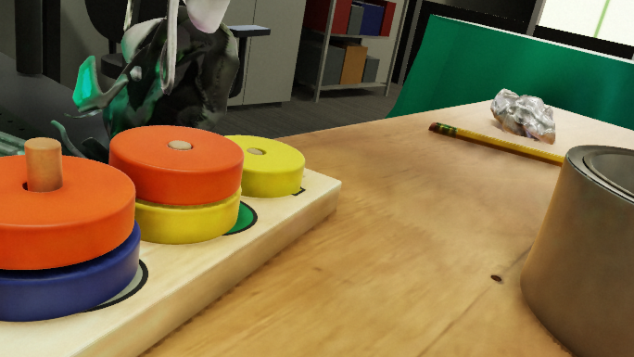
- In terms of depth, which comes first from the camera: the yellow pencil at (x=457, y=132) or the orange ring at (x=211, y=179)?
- the orange ring
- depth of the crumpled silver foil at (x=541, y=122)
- 15.5 inches
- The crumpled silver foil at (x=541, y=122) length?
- 2.1 inches
